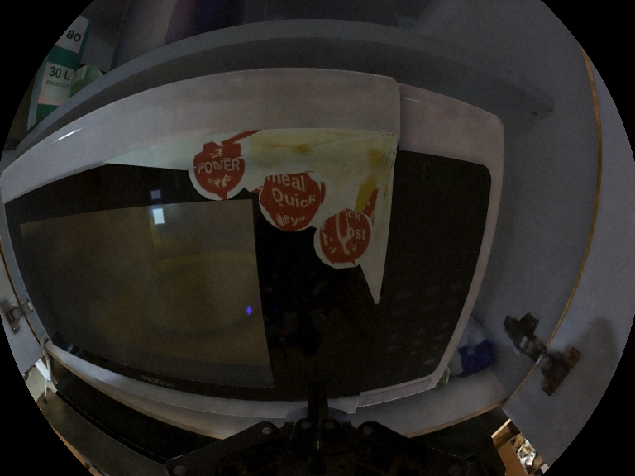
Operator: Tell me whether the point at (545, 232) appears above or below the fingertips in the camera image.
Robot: The point at (545, 232) appears above the fingertips in the camera image.
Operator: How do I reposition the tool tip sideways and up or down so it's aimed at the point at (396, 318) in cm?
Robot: Shift it 5.4 cm right and 4.9 cm up.
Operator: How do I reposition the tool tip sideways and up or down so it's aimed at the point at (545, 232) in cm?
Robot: Shift it 25.0 cm right and 11.1 cm up.
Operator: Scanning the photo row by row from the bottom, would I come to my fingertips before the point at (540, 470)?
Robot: Nope.
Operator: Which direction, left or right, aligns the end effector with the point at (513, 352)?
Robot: The answer is right.
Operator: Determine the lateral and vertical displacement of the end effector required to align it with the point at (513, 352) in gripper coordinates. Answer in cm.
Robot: Move 24.9 cm right and 4.1 cm down.
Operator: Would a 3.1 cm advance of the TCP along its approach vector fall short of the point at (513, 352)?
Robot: yep
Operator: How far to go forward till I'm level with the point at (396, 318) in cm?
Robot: 1.4 cm forward.
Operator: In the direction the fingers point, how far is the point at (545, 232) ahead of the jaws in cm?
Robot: About 2.8 cm along the axis.
